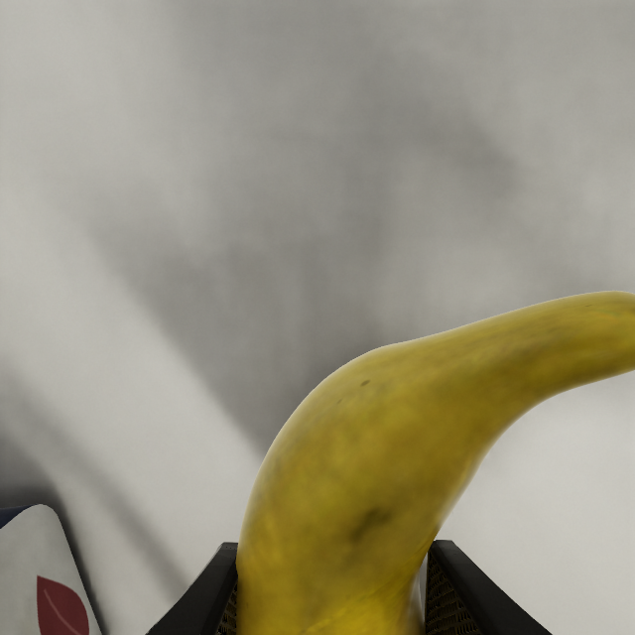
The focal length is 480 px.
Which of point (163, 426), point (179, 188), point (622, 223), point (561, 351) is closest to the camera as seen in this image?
point (561, 351)

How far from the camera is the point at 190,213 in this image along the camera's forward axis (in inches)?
5.21

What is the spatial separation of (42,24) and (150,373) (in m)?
0.100

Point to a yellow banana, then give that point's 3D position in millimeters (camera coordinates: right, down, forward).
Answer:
[325,486], at (1, 26, 74)

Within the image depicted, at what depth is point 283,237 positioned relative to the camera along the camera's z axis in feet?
0.419

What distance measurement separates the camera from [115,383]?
15.4 centimetres

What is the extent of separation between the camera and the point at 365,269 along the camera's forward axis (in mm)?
125

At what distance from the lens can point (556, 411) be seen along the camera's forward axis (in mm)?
123

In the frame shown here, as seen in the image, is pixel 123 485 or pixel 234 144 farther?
pixel 123 485

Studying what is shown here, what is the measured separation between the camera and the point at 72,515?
0.174 metres

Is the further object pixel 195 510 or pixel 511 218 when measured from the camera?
pixel 195 510

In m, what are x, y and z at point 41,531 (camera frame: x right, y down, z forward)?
(-0.092, 0.072, 0.162)

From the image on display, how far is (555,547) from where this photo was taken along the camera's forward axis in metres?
0.133

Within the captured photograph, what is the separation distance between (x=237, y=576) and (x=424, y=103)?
0.351 ft

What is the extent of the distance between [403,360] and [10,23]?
0.457ft

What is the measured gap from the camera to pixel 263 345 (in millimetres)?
138

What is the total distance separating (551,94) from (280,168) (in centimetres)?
6.4

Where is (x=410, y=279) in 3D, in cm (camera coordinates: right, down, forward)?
(2.4, -1.0, 12.3)
